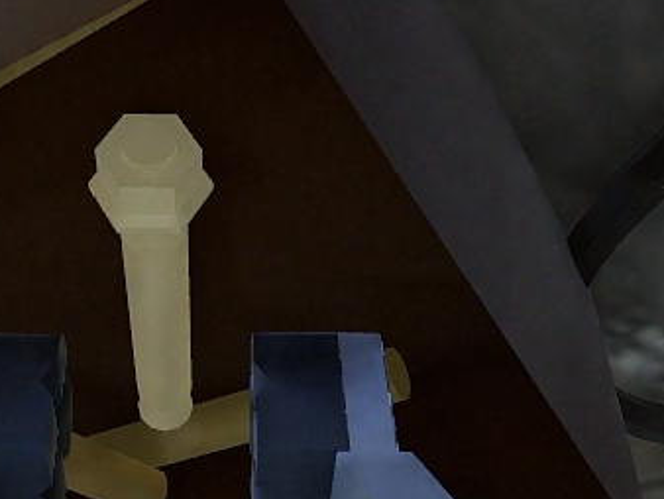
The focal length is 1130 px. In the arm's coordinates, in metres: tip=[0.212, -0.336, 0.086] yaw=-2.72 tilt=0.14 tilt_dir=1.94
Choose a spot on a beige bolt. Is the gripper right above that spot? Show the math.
Beige bolt: at (160, 325)
Going straight down, the gripper lands at: (161, 302)
Gap right in the picture ≈ 0.000 m
Gap up in the picture ≈ -0.005 m
Picture right, in the arm's axes = (cos(yaw), sin(yaw)) = (cos(-2.72), sin(-2.72)) = (-0.912, -0.409)
Picture up, in the arm's axes = (-sin(yaw), cos(yaw)) = (0.409, -0.912)
Move = gap right × picture right + gap up × picture up = 0.000 × (-0.912, -0.409) + (-0.005) × (0.409, -0.912) = (-0.002, 0.005) m
New position = tip + move = (0.212, -0.336) + (-0.002, 0.005) = (0.210, -0.331) m
Length of the move = √((-0.002)² + 0.005²) = 0.005 m
Lined up (within 0.02 m)? 0.005 < 0.02, so yes
